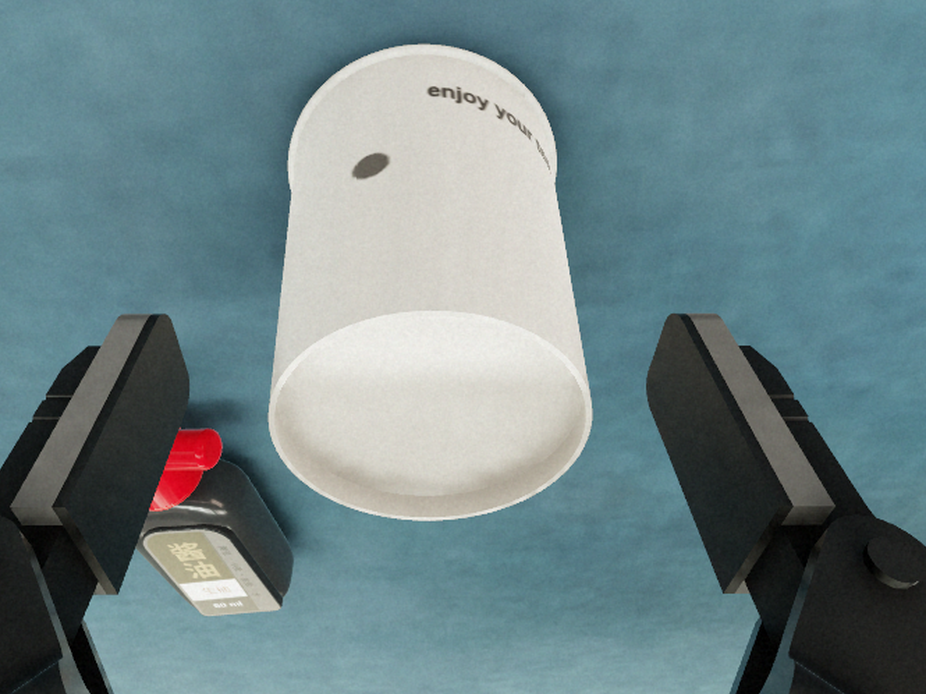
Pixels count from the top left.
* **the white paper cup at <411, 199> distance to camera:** 0.105 m
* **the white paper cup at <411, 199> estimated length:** 0.106 m
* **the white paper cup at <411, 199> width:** 0.051 m
